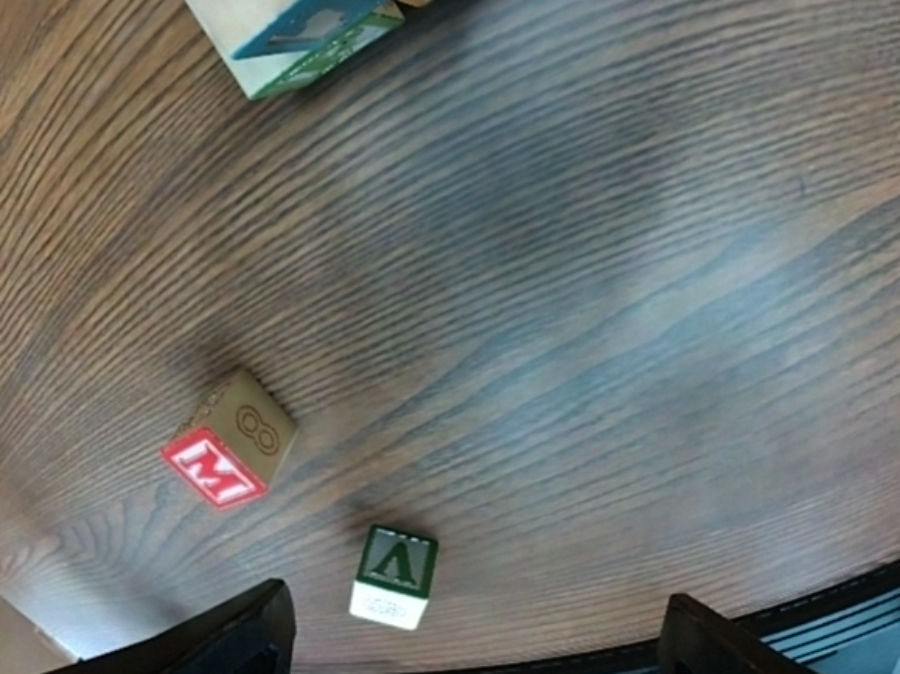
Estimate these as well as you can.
Depth estimate for the alphabet block located at column 229, row 426, please. Report lengths in inches. 5.7
Depth estimate for the block located at column 401, row 587, please. Report lengths in inches. 7.2
Depth estimate for the point at column 376, row 92, please. Report lengths in inches. 4.2
Depth estimate for the point at column 432, row 480, please. Report lengths in inches. 7.2
